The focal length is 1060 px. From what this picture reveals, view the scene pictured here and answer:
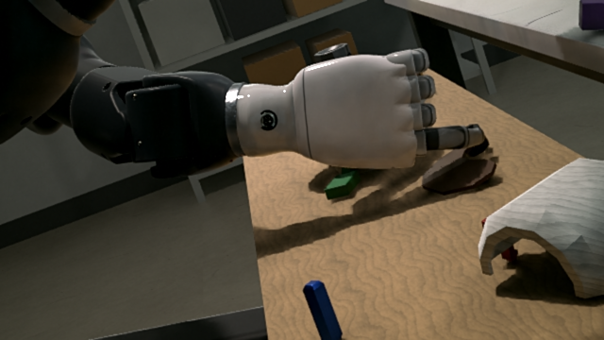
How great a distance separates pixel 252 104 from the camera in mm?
766

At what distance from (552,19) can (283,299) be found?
11.15 inches

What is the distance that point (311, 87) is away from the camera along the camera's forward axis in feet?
2.506

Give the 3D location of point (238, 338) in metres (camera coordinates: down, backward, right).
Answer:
(0.154, -0.969, -0.058)

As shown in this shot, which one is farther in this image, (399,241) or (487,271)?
(399,241)

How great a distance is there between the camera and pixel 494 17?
2.816 feet

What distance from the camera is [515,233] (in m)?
0.530

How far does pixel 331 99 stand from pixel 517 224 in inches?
10.20

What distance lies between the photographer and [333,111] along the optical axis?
29.93 inches

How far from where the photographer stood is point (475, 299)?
56.4cm

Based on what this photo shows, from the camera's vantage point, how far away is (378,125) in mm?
755

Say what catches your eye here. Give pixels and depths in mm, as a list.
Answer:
- pin [325, 321]: 568 mm
- curved white cover [571, 233]: 511 mm

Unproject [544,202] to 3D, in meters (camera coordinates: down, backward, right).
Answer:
(0.016, -0.528, 0.120)

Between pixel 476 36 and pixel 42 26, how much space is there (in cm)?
77.4

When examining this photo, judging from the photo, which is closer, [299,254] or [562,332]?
[562,332]

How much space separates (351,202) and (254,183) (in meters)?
0.198

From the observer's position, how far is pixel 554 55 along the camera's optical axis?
719 mm

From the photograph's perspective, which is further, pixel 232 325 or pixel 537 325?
pixel 232 325
